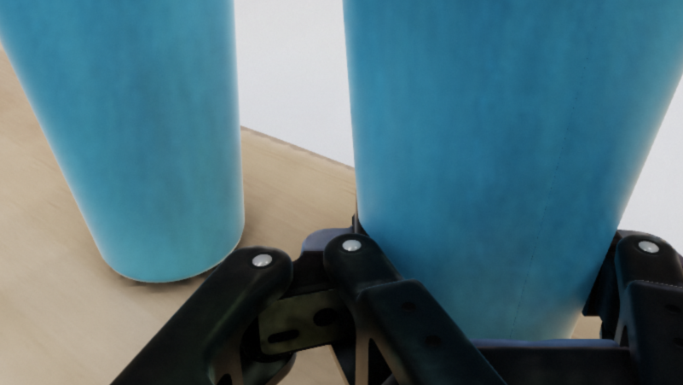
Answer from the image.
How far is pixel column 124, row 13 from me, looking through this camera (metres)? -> From the lens, pixel column 124, row 13 is about 0.139 meters away.
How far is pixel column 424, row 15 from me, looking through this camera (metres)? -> From the lens, pixel column 424, row 15 is about 0.085 meters away.
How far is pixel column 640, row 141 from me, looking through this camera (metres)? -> From the lens, pixel column 640, row 141 is about 0.097 meters away.
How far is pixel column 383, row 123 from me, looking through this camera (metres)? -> From the lens, pixel column 383, row 123 is about 0.104 meters away.
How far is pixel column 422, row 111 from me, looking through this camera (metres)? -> From the lens, pixel column 422, row 111 is about 0.095 meters away.
